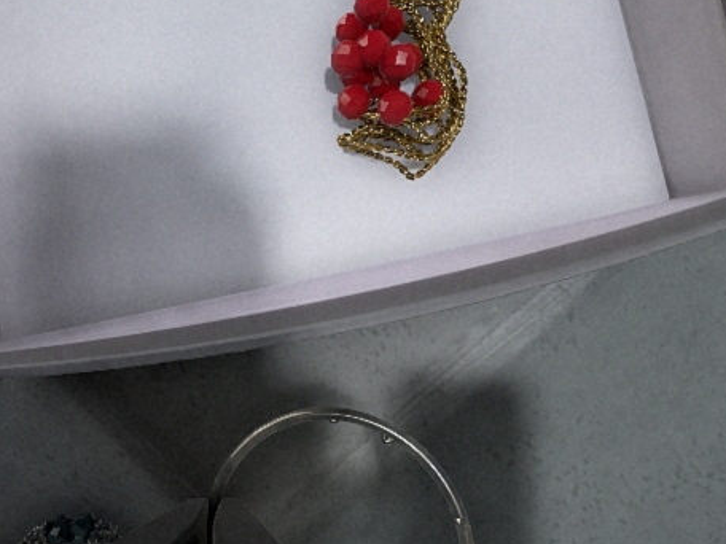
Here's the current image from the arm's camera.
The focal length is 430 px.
- I want to know how far the silver hoop @ (338, 415) is from the camera. Answer in inches. Roughly is fine. Return JSON.
- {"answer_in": 3}
- Could you check if the dark bead bracelet @ (91, 536) is closer to the camera than 3 in? Return JSON.
- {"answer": false}
- Quick one: depth of the gold chain @ (352, 51) in inches? Roughly is fine. Return JSON.
- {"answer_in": 4}
- quick q: the spot at (413, 35) under 6 in from the cam? Return JSON.
- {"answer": true}
